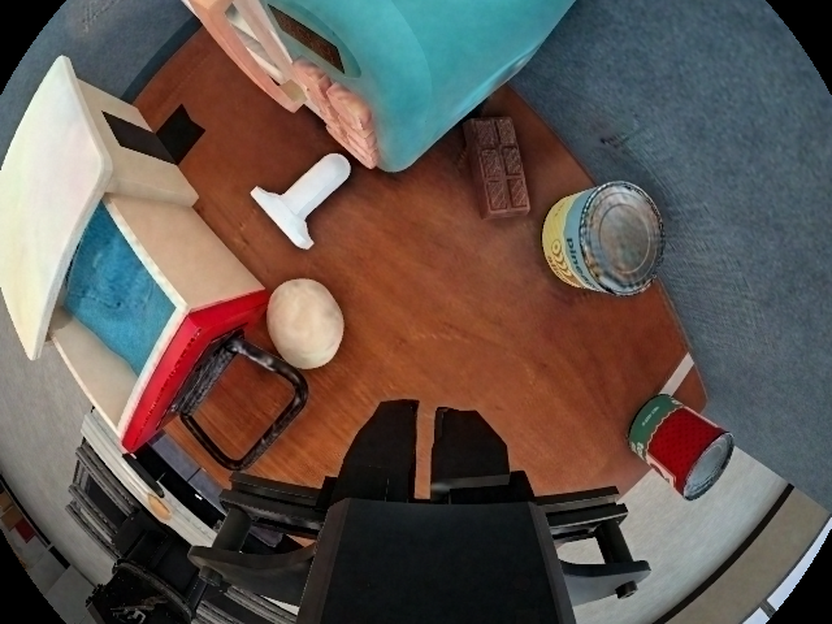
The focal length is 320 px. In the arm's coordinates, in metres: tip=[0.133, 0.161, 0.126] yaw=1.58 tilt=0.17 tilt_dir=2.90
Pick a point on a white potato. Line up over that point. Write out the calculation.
White potato: at (302, 332)
Where the gripper would land: (414, 342)
Error right in the image ≈ -0.062 m
Error up in the image ≈ 0.016 m
Image right, in the arm's axes = (cos(yaw), sin(yaw)) = (cos(1.58), sin(1.58)) = (-0.009, 1.000)
Image up, in the arm's axes = (-sin(yaw), cos(yaw)) = (-1.000, -0.009)
Move = error right × image right + error up × image up = -0.062 × (-0.009, 1.000) + 0.016 × (-1.000, -0.009) = (-0.015, -0.062) m
New position = tip + move = (0.133, 0.161) + (-0.015, -0.062) = (0.118, 0.099) m
Length of the move = √((-0.015)² + (-0.062)²) = 0.064 m
Already lined up (within 0.02 m)? 0.064 ≥ 0.02, so no
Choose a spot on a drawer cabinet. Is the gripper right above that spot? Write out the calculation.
Drawer cabinet: at (85, 161)
Where the gripper would land: (414, 342)
Error right in the image ≈ -0.158 m
Error up in the image ≈ 0.110 m
Image right, in the arm's axes = (cos(yaw), sin(yaw)) = (cos(1.58), sin(1.58)) = (-0.009, 1.000)
Image up, in the arm's axes = (-sin(yaw), cos(yaw)) = (-1.000, -0.009)
Move = error right × image right + error up × image up = -0.158 × (-0.009, 1.000) + 0.110 × (-1.000, -0.009) = (-0.109, -0.159) m
New position = tip + move = (0.133, 0.161) + (-0.109, -0.159) = (0.024, 0.002) m
Length of the move = √((-0.109)² + (-0.159)²) = 0.193 m
Lined up (within 0.02 m)? 0.193 ≥ 0.02, so no
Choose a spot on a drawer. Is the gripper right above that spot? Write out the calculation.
Drawer: at (183, 268)
Where the gripper would land: (414, 342)
Error right in the image ≈ -0.115 m
Error up in the image ≈ 0.054 m
Image right, in the arm's axes = (cos(yaw), sin(yaw)) = (cos(1.58), sin(1.58)) = (-0.009, 1.000)
Image up, in the arm's axes = (-sin(yaw), cos(yaw)) = (-1.000, -0.009)
Move = error right × image right + error up × image up = -0.115 × (-0.009, 1.000) + 0.054 × (-1.000, -0.009) = (-0.053, -0.115) m
New position = tip + move = (0.133, 0.161) + (-0.053, -0.115) = (0.080, 0.046) m
Length of the move = √((-0.053)² + (-0.115)²) = 0.127 m
Lined up (within 0.02 m)? 0.127 ≥ 0.02, so no
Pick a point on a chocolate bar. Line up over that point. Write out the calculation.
Chocolate bar: at (490, 178)
Where the gripper would land: (414, 342)
Error right in the image ≈ 0.045 m
Error up in the image ≈ 0.102 m
Image right, in the arm's axes = (cos(yaw), sin(yaw)) = (cos(1.58), sin(1.58)) = (-0.009, 1.000)
Image up, in the arm's axes = (-sin(yaw), cos(yaw)) = (-1.000, -0.009)
Move = error right × image right + error up × image up = 0.045 × (-0.009, 1.000) + 0.102 × (-1.000, -0.009) = (-0.102, 0.044) m
New position = tip + move = (0.133, 0.161) + (-0.102, 0.044) = (0.031, 0.205) m
Length of the move = √((-0.102)² + 0.044²) = 0.111 m
Already lined up (within 0.02 m)? 0.111 ≥ 0.02, so no
